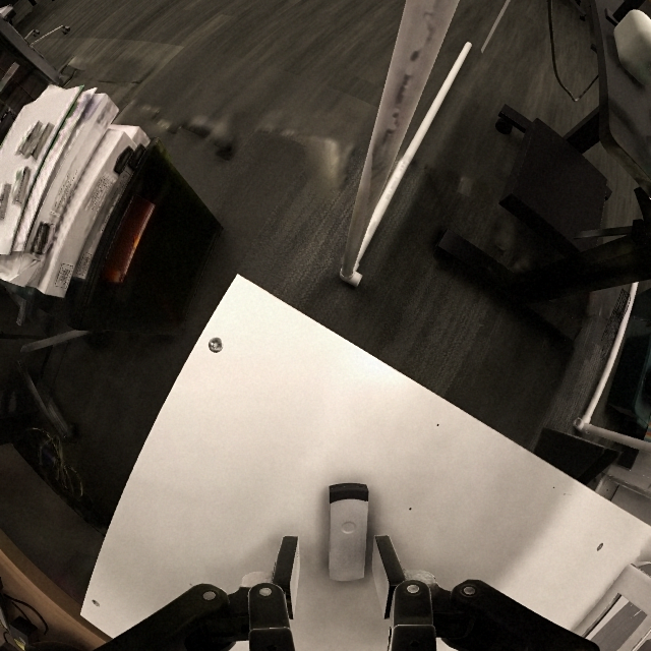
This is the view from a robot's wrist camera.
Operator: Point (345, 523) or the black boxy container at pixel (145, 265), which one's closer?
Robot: Point (345, 523).
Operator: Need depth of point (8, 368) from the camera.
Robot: Roughly 76.6 centimetres.
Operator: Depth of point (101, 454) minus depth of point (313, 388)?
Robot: Roughly 80.8 centimetres.
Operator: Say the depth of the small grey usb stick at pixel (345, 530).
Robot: Roughly 12.6 centimetres.
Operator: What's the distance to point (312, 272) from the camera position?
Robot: Roughly 99.5 centimetres.
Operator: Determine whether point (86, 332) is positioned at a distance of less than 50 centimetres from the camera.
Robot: No.
